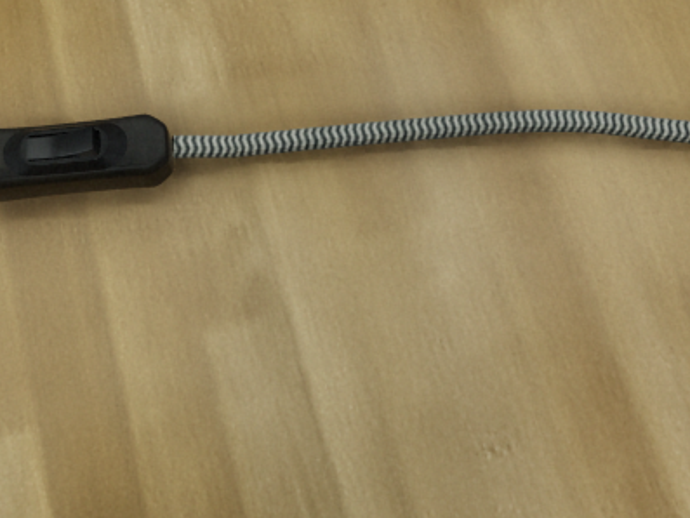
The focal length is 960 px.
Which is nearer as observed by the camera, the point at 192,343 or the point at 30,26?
the point at 192,343

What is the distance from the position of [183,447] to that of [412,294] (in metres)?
0.082

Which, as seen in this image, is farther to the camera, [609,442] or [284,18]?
[284,18]

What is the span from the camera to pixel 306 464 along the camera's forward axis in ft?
0.916

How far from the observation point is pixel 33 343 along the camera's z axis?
286 millimetres

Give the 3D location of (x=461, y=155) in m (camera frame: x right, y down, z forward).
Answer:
(0.037, -0.033, 0.308)

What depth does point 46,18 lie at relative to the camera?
0.316 m

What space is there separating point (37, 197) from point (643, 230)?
190 mm

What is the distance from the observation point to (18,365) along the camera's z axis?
0.284m

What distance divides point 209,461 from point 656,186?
0.163 m

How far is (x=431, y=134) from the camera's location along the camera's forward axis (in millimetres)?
303

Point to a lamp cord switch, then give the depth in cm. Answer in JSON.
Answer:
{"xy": [94, 162], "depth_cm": 28.3}

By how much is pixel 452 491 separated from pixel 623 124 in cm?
12.6

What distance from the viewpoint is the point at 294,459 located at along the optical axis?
0.917 feet

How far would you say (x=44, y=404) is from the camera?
0.281 metres

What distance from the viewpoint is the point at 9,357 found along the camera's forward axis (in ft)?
0.934

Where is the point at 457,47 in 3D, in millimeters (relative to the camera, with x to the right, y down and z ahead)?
(38, -71, 319)
